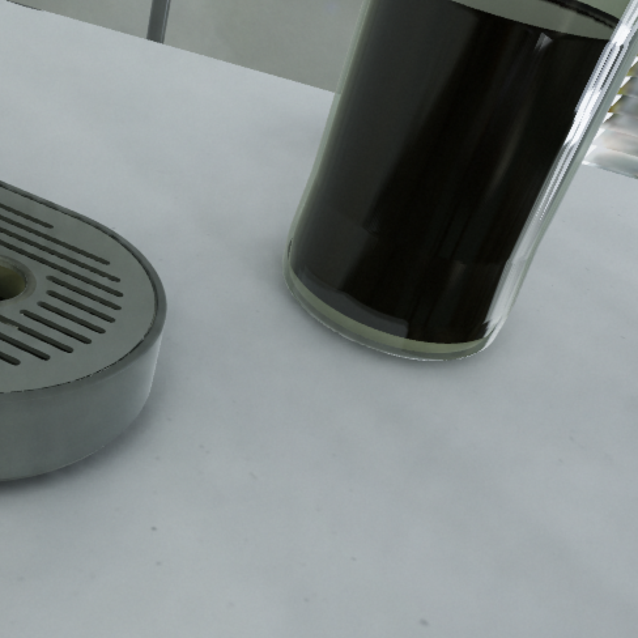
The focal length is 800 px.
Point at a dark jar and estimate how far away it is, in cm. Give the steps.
Pixel: (408, 134)
Edge pixels: (345, 61), (573, 178)
Size in the image = √((573 − 345)² + (178 − 61)²) = 256 px
True size ≈ 8.4 cm
Depth = focal length × true size ÷ size in the image = 800 × 8.4 ÷ 256 = 26.2 cm
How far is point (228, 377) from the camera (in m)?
0.262
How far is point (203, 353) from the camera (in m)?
0.270
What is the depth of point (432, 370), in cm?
29.1
